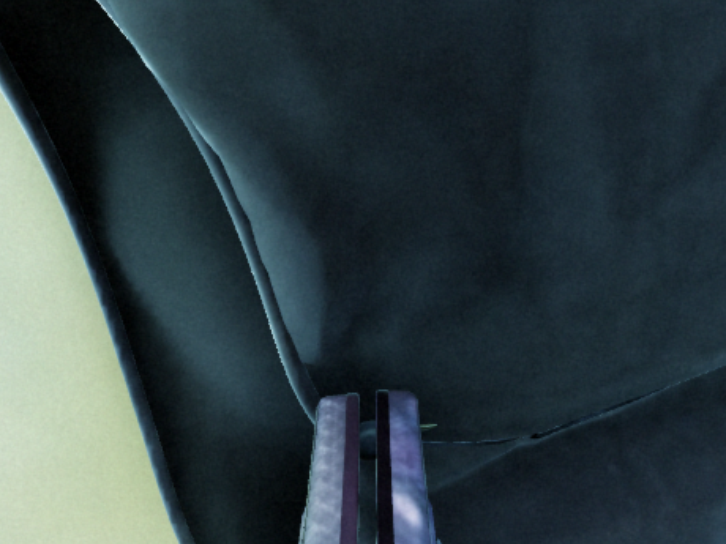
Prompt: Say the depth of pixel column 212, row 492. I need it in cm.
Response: ~14.0 centimeters

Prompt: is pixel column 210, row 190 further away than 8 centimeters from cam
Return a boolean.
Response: True

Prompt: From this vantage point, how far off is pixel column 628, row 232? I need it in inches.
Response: ~3.4 inches

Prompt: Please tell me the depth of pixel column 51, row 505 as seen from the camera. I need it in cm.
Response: ~16.9 centimeters

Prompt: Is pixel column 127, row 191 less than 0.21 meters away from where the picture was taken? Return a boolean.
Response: True

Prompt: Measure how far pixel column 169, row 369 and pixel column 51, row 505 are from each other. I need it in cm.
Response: ~7.6 centimeters

